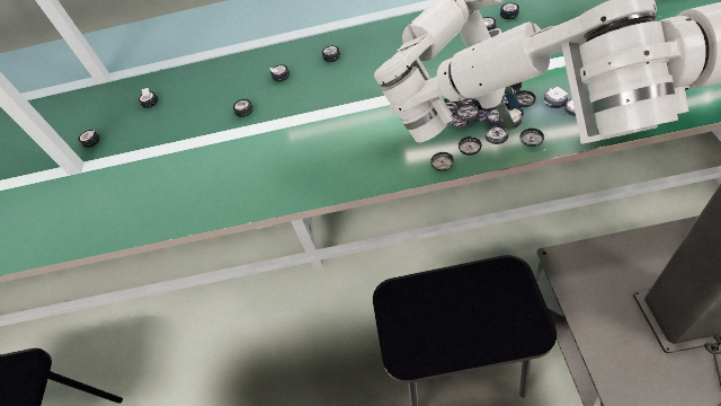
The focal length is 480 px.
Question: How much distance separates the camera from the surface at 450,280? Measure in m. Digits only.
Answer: 1.28

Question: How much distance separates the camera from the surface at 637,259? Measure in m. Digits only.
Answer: 1.40

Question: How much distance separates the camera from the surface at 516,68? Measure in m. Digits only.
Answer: 0.65

